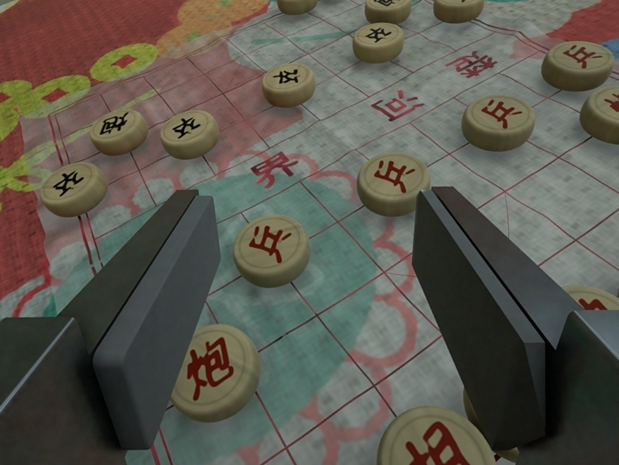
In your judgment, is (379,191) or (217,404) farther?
(379,191)

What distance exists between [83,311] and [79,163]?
17.6cm

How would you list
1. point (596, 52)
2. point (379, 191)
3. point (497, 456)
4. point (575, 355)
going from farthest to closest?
1. point (596, 52)
2. point (379, 191)
3. point (497, 456)
4. point (575, 355)

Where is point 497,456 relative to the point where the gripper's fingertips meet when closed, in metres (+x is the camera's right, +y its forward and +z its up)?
(0.047, 0.025, -0.059)

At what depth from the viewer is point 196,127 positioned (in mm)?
196

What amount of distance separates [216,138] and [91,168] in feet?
0.19

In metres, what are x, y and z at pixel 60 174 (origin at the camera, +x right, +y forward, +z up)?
(-0.117, 0.190, 0.027)

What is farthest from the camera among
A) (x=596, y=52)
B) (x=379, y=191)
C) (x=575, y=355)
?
(x=596, y=52)

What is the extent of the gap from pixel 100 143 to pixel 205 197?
0.520 ft

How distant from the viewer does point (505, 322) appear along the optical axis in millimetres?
42

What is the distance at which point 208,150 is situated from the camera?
19.8 centimetres

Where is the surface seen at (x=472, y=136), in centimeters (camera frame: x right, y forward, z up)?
(6.8, 17.0, 4.0)

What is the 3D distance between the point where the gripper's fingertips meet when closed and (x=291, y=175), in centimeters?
10.6

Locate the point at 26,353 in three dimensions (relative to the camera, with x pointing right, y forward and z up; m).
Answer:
(-0.023, 0.032, -0.010)

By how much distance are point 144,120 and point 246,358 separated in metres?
0.15

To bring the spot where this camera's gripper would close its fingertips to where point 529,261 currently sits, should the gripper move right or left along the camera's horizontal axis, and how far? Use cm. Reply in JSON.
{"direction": "right", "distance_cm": 2.7}

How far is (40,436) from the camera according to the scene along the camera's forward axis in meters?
0.03

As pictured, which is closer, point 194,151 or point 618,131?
point 618,131

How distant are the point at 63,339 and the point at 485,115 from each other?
0.17m

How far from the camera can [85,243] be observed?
0.18m

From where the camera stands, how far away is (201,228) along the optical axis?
0.07m

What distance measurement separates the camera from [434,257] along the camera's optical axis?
6.6 centimetres

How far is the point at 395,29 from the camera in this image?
225mm

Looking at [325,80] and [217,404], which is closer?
[217,404]

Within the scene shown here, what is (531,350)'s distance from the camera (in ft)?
0.13

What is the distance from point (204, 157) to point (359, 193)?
86 mm

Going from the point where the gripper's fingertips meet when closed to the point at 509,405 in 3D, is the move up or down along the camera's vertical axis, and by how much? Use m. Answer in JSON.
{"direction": "down", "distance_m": 0.019}
